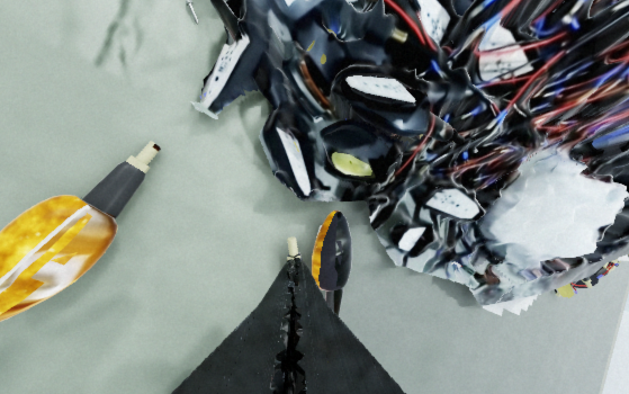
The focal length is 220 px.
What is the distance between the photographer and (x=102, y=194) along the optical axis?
129 millimetres

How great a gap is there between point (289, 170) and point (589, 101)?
303mm

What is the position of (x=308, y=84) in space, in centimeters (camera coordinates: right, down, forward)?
(-0.6, -10.1, 20.5)

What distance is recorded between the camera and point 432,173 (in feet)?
0.907

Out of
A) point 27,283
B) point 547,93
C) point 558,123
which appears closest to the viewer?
point 27,283

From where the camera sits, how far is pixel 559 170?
1.030ft

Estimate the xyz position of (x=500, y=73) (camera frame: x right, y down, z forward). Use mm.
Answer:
(170, -113, 222)

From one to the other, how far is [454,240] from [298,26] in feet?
1.087

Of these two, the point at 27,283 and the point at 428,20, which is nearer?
the point at 27,283

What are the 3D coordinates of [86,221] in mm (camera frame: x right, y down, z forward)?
(-125, 13, 115)

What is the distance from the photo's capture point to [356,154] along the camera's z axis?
0.222 metres

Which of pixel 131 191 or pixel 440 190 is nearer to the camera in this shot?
pixel 131 191

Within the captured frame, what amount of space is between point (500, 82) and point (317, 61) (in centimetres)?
16.8

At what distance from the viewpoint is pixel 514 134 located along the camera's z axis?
0.259 meters

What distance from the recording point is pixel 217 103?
0.153 meters

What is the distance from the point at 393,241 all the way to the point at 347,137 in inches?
4.83

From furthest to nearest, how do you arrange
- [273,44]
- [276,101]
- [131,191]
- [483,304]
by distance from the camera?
1. [483,304]
2. [276,101]
3. [273,44]
4. [131,191]

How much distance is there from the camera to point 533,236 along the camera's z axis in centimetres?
30.7

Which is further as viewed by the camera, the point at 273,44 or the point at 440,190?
the point at 440,190

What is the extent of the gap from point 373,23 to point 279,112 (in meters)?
0.104

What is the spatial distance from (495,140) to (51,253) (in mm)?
390

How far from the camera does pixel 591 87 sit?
210mm

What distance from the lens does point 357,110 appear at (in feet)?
0.581
